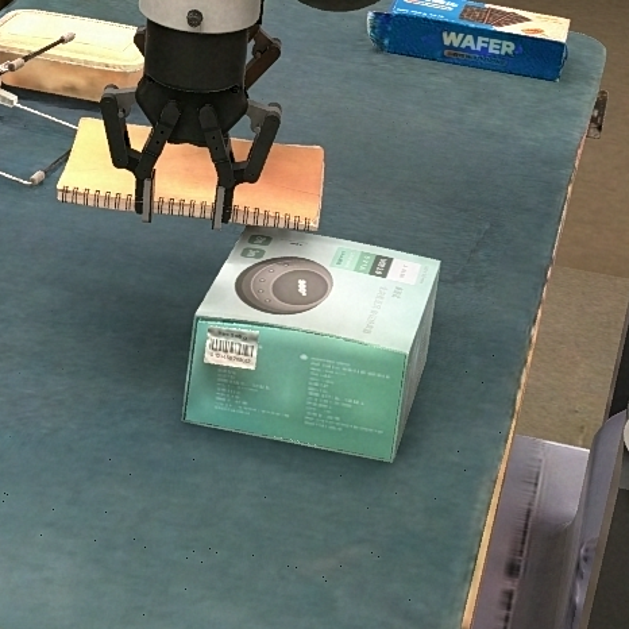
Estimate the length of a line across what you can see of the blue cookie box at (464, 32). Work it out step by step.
Physical size ≈ 24.0 cm
Edge pixels: (367, 16), (568, 51)
Size in the image = √((568 - 367)² + (51 - 16)²) = 204 px
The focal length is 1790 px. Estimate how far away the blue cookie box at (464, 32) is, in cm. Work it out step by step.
Depth = focal length × physical size / size in the image = 1790 × 24.0 / 204 = 210.6 cm
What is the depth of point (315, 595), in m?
1.187
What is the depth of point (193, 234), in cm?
165.2
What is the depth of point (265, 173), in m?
1.471
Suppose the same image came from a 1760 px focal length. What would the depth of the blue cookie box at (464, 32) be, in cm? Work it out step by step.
Depth = focal length × physical size / size in the image = 1760 × 24.0 / 204 = 207.1 cm
